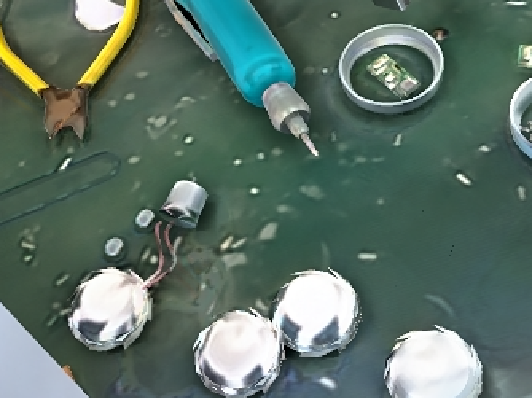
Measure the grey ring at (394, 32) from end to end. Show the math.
Actual size: about 5.9 cm
Edges: (339, 69), (442, 69)
Apparent size = 442 - 339 = 103 px
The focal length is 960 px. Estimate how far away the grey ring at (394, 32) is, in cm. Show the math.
Depth = focal length * actual size / apparent size = 960 * 5.9 / 103 = 55.0 cm
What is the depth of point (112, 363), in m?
0.490
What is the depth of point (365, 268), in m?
0.492
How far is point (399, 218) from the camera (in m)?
0.505
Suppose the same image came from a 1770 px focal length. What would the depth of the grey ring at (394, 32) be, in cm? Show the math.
Depth = focal length * actual size / apparent size = 1770 * 5.9 / 103 = 101.4 cm
